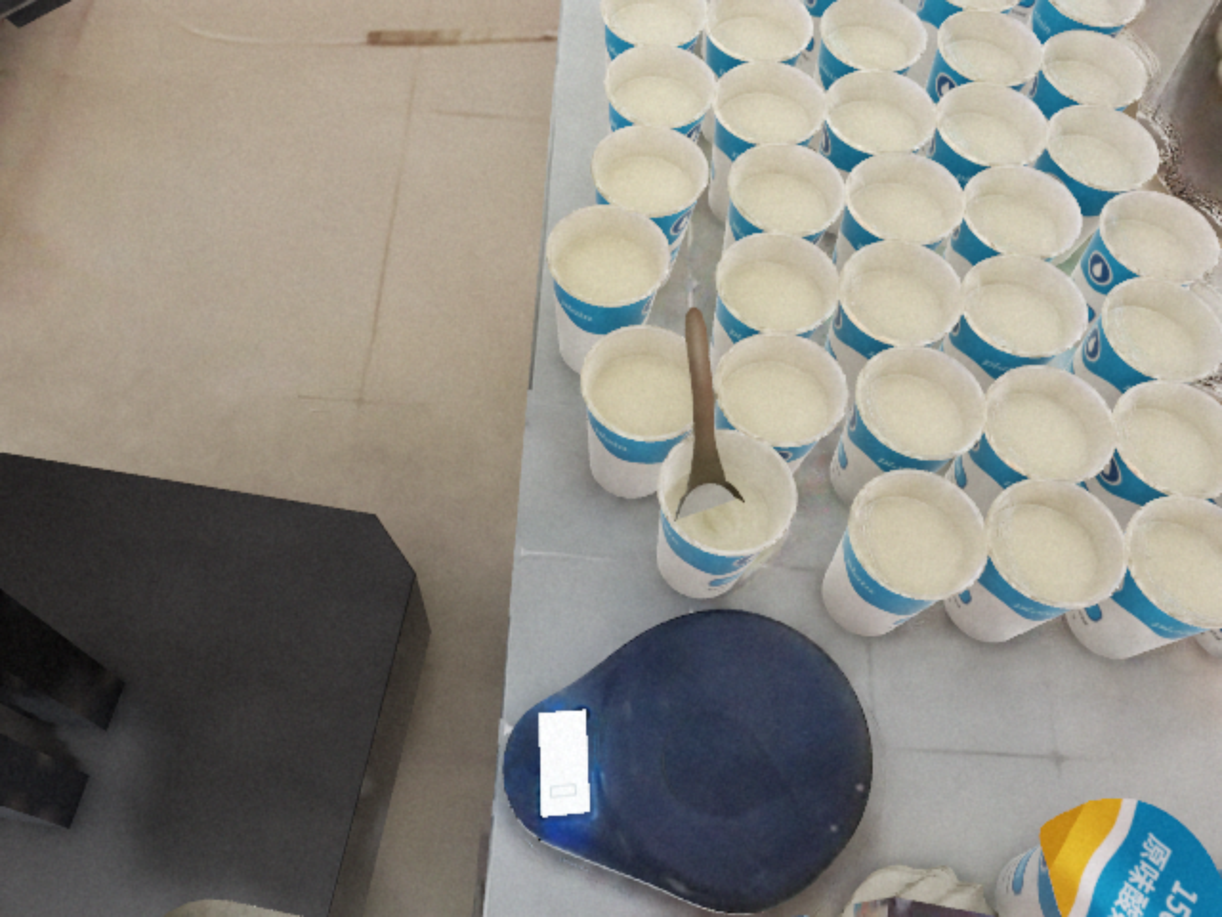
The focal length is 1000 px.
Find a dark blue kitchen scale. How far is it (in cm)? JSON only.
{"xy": [722, 702], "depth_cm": 50.9}
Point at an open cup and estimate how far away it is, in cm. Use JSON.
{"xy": [632, 155], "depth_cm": 62.3}
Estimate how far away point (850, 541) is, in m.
0.493
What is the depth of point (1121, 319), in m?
0.597
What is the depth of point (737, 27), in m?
0.687
